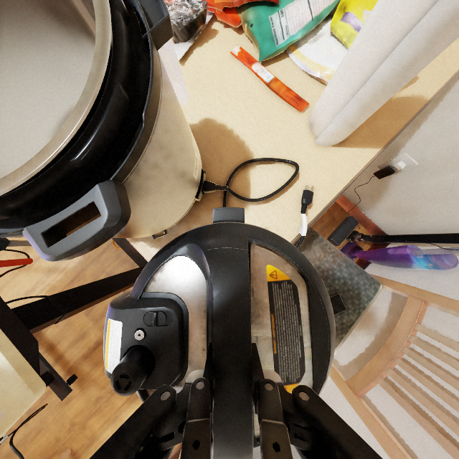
Question: Looking at this photo, what's the depth of the black power cord near (292, 163), in metres? Answer in a sentence.
Answer: The black power cord near (292, 163) lies at roughly 0.323 meters from the camera.

Question: What lateral offset separates the black power cord near (292, 163) from the gripper's fingertips, in metres? Answer in a sentence.
Answer: The left-right offset of the black power cord near (292, 163) with respect to the end effector is 0.137 meters to the right.

